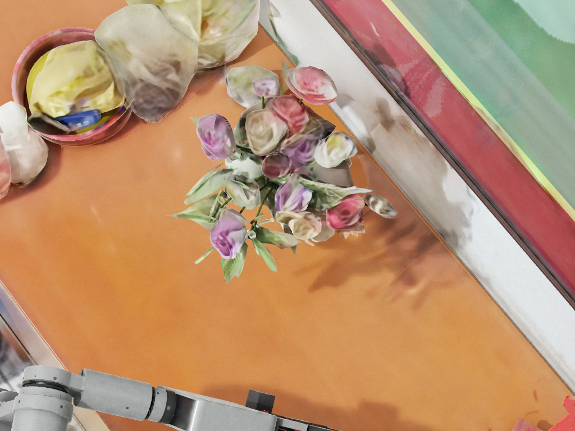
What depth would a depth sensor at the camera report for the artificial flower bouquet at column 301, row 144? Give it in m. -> 1.85
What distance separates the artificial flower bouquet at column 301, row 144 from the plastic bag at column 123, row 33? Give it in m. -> 0.40
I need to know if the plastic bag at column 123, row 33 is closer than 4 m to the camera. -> Yes
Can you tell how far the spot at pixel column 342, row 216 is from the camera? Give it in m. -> 1.87
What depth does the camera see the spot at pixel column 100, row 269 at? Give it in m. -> 2.12
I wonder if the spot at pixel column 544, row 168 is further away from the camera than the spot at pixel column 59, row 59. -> No
